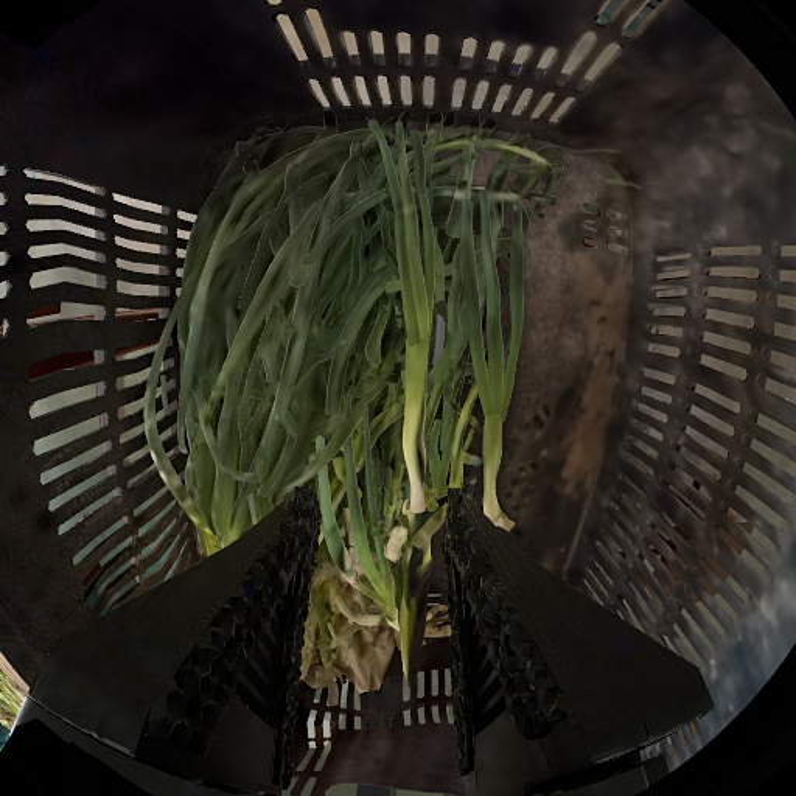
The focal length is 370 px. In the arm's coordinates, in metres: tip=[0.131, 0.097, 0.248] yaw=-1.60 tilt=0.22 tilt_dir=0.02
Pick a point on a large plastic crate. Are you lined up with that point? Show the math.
Large plastic crate: at (190, 94)
Where the gripper would land: (392, 370)
Offset right in the image ≈ -0.137 m
Offset up in the image ≈ 0.203 m
Image right, in the arm's axes = (cos(yaw), sin(yaw)) = (cos(-1.60), sin(-1.60)) = (-0.029, -1.000)
Image up, in the arm's axes = (-sin(yaw), cos(yaw)) = (1.000, -0.029)
Move = offset right × image right + offset up × image up = -0.137 × (-0.029, -1.000) + 0.203 × (1.000, -0.029) = (0.207, 0.131) m
Target = tip + move = (0.131, 0.097) + (0.207, 0.131) = (0.338, 0.228) m
Distance to move = √(0.207² + 0.131²) = 0.245 m
Lined up (within 0.02 m)? 0.245 ≥ 0.02, so no
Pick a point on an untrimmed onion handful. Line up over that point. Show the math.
Untrimmed onion handful: at (294, 383)
Where the gripper would land: (392, 370)
Offset right in the image ≈ -0.064 m
Offset up in the image ≈ 0.000 m
Image right, in the arm's axes = (cos(yaw), sin(yaw)) = (cos(-1.60), sin(-1.60)) = (-0.029, -1.000)
Image up, in the arm's axes = (-sin(yaw), cos(yaw)) = (1.000, -0.029)
Move = offset right × image right + offset up × image up = -0.064 × (-0.029, -1.000) + 0.000 × (1.000, -0.029) = (0.002, 0.064) m
Target = tip + move = (0.131, 0.097) + (0.002, 0.064) = (0.133, 0.161) m
Distance to move = √(0.002² + 0.064²) = 0.064 m
Lined up to begin with (within 0.02 m)? 0.064 ≥ 0.02, so no
